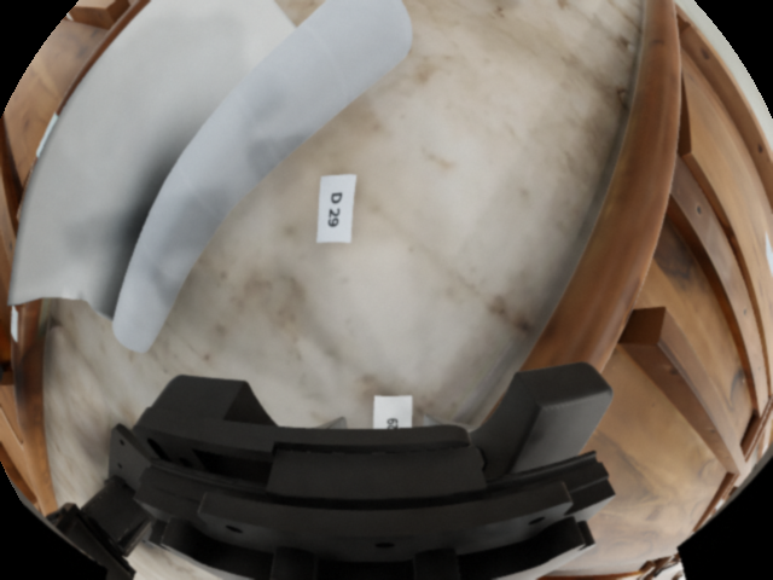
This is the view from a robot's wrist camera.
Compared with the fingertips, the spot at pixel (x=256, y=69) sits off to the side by 6 centimeters left.
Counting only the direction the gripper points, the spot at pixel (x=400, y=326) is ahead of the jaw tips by 3 centimeters.
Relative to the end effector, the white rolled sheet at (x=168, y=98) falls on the left.
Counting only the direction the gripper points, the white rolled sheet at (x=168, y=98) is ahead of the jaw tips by 3 centimeters.
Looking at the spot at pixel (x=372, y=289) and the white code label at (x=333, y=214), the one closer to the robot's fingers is the spot at pixel (x=372, y=289).
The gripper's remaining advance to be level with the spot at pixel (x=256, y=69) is 2 centimeters.
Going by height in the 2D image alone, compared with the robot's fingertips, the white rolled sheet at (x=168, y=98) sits higher.
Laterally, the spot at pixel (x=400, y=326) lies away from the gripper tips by 1 centimeter right.
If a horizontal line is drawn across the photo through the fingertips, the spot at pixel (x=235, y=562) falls below it.
